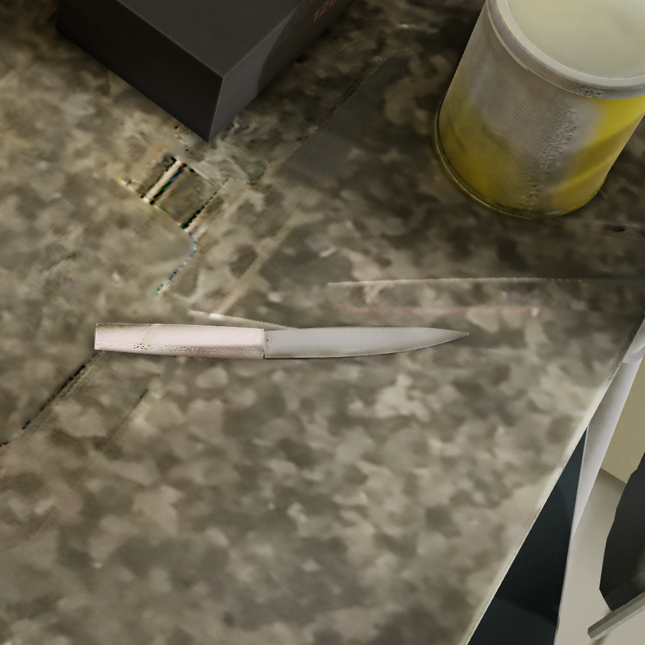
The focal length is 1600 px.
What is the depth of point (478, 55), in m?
0.774
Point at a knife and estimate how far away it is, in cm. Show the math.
Location: (228, 339)
Endpoints: (94, 341), (440, 343)
Span in the image = √((440 − 94)² + (343 − 341)²) = 346 px
Real span ≈ 16.7 cm
Depth = focal length × real span ÷ span in the image = 1600 × 16.7 ÷ 346 = 77.2 cm
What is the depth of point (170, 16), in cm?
77.5
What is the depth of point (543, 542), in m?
1.081
